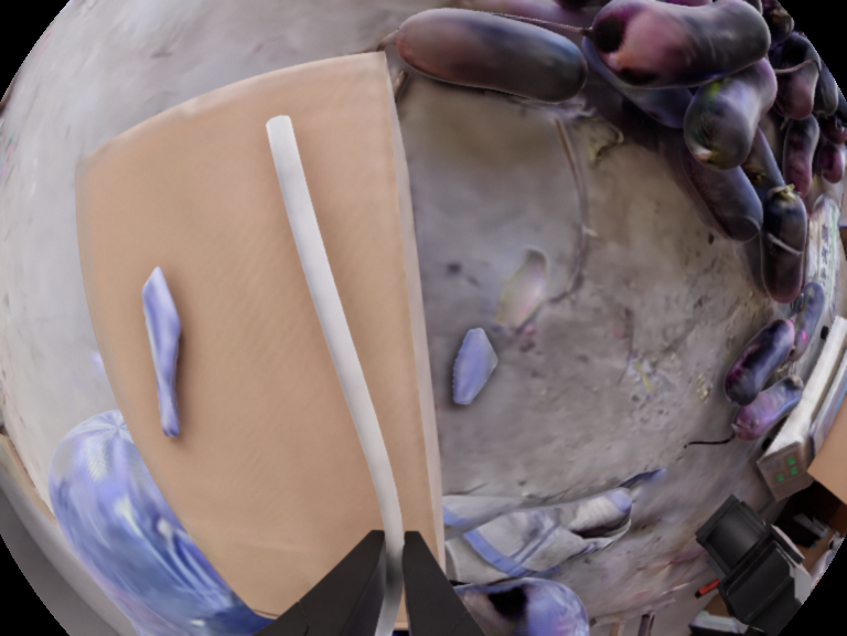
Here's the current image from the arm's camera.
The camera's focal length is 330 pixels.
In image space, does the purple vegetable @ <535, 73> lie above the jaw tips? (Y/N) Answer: Y
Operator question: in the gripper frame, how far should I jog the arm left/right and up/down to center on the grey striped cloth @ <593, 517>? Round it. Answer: Right: 19 centimeters, then down: 19 centimeters
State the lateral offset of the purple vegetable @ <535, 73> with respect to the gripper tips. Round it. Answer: Right: 9 centimeters
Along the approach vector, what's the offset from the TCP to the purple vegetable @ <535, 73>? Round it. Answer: 15 centimeters
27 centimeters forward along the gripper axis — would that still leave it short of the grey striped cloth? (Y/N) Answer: N
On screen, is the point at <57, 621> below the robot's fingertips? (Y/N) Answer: Y
